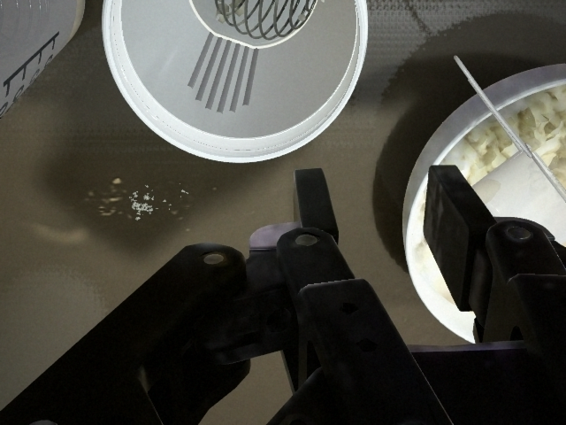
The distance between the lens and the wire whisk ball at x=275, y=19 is 29 cm.
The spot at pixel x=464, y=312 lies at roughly 37 cm from the camera.
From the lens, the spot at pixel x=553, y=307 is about 10 cm away.
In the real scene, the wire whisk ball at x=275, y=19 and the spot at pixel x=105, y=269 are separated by 21 cm, point to point.
